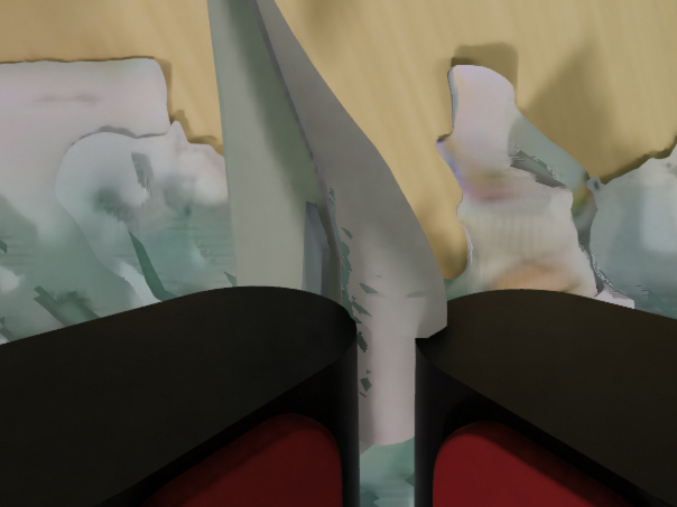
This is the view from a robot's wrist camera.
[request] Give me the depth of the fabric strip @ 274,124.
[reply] The fabric strip @ 274,124 lies at roughly 140 millimetres from the camera.
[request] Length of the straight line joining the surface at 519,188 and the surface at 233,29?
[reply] Going straight from the surface at 519,188 to the surface at 233,29 covers 135 millimetres.
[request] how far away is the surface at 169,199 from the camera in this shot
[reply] The surface at 169,199 sits 274 millimetres from the camera.
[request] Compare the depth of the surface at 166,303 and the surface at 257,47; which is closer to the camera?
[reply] Between the surface at 166,303 and the surface at 257,47, the one closer to the camera is the surface at 166,303.
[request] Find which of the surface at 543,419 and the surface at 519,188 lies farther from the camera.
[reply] In terms of distance to the camera, between the surface at 543,419 and the surface at 519,188 the larger belongs to the surface at 519,188.
